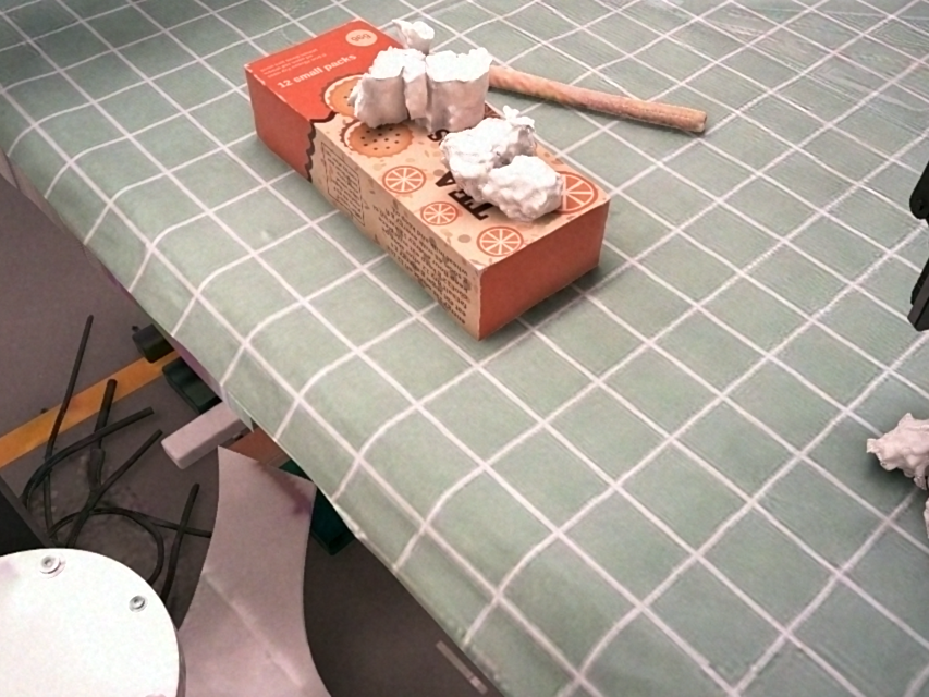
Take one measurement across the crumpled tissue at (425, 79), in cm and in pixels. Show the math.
Actual span ~ 6.3 cm
Endpoints: (369, 70), (487, 89)
Span in pixels = sqrt((487 - 369)**2 + (89 - 70)**2) = 120 px
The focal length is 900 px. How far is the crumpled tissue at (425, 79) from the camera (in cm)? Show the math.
Depth = focal length * actual span / span in pixels = 900 * 6.3 / 120 = 47.2 cm
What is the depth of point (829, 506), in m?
0.407
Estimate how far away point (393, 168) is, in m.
0.471
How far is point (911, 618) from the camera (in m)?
0.374
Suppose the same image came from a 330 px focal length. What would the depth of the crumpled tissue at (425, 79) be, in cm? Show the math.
Depth = focal length * actual span / span in pixels = 330 * 6.3 / 120 = 17.3 cm
